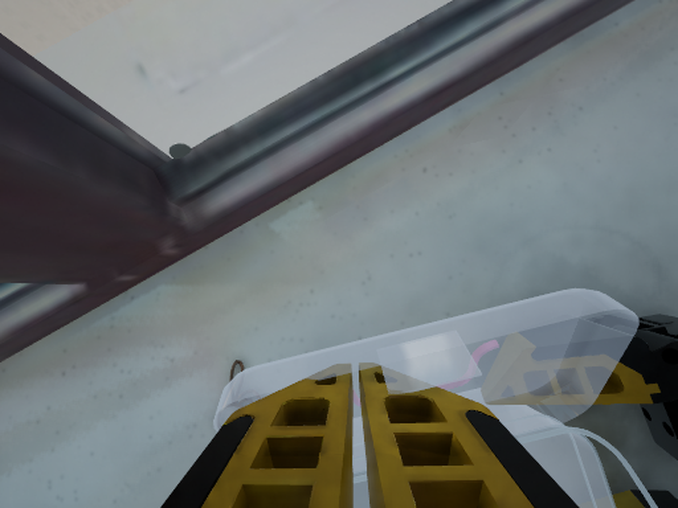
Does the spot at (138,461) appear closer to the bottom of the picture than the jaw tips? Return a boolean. True.
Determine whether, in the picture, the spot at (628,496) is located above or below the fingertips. Below.
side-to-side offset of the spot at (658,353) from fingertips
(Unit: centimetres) Right: 11 centimetres.
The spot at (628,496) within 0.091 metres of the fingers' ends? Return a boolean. False
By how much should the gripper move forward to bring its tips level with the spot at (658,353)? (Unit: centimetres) 2 centimetres.
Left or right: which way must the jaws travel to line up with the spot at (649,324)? Right.
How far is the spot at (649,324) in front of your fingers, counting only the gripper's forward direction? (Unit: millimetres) 41 millimetres.
